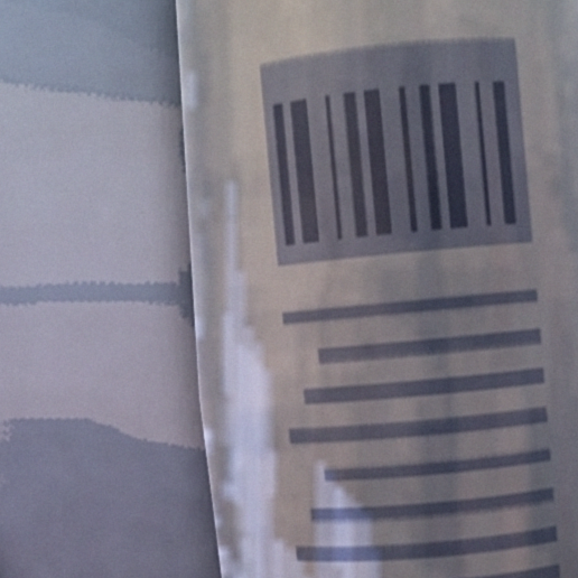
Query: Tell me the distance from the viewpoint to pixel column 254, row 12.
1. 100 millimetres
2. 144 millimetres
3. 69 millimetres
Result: 1
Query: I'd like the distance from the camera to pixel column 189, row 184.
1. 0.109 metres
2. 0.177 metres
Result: 1
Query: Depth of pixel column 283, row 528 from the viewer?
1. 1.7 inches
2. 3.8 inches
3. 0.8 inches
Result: 2
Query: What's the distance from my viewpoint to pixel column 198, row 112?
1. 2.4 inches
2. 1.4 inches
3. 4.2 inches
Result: 3
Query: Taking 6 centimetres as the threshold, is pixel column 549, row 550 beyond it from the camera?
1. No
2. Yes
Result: 2
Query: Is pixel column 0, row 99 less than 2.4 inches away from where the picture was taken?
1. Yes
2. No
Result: 2
